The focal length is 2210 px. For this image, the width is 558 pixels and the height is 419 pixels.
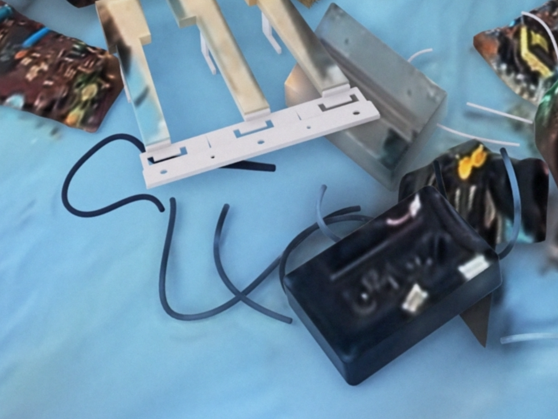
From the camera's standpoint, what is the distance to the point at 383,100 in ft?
4.75

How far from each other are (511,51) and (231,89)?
196mm

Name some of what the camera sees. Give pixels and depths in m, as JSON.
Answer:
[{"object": "black plastic adaptor", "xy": [438, 252], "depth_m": 1.327}]

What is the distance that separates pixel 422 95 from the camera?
1450 millimetres

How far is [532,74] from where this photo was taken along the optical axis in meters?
1.48

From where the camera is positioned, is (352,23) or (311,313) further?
(352,23)

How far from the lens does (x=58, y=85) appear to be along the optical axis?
148.9 centimetres

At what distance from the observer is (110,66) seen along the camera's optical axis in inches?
59.14

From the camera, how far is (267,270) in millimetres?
1366

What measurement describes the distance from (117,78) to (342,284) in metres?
0.26

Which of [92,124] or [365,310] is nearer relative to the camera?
[365,310]

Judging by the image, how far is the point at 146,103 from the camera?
1.44 m

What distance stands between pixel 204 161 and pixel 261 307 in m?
0.12

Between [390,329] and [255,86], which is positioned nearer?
[390,329]

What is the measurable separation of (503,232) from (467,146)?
0.08 metres

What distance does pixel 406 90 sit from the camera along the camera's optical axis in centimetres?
145.4

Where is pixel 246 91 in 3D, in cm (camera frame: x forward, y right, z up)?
(144.3, -2.1, 7.7)

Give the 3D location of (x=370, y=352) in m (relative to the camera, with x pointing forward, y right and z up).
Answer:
(1.292, 0.053, -0.083)
